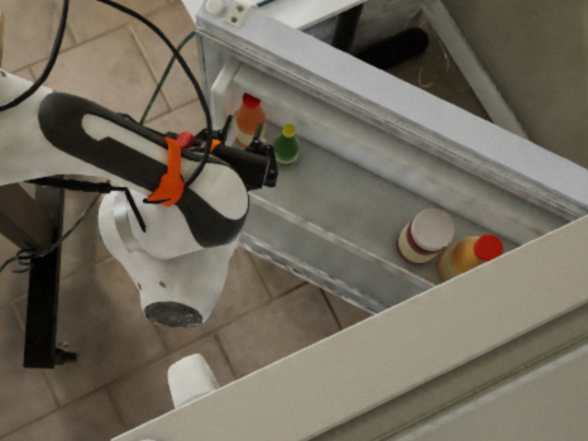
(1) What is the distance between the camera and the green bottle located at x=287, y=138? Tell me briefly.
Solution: The range from the camera to the green bottle located at x=287, y=138 is 115.7 cm.
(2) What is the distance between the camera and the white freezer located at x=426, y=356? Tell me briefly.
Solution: The range from the camera to the white freezer located at x=426, y=356 is 45.1 cm.
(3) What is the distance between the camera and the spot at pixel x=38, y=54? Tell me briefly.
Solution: The range from the camera to the spot at pixel x=38, y=54 is 210.5 cm.
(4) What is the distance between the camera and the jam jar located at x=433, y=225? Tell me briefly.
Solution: The range from the camera to the jam jar located at x=433, y=225 is 111.6 cm.
